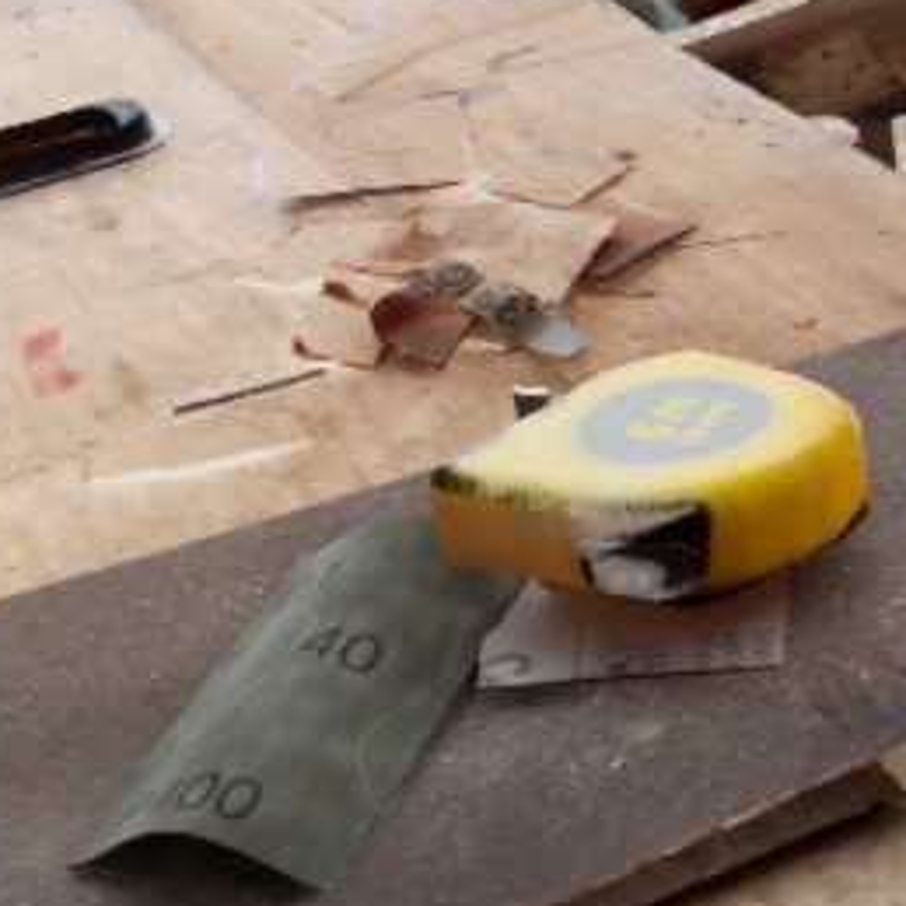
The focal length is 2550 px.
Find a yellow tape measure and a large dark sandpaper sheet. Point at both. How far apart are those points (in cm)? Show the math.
Yellow tape measure: pixel (757, 459), depth: about 55.8 cm
Large dark sandpaper sheet: pixel (526, 792), depth: about 52.4 cm
Offset across the image: about 8.2 cm
Depth offset = 55.8 - 52.4 = 3.4 cm
Distance = sqrt(offset across the image^2 + depth offset^2) = sqrt(8.2^2 + 3.4^2) = 8.9 cm
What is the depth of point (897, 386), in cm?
66.2
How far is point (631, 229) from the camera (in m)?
0.770
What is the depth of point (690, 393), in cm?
59.1
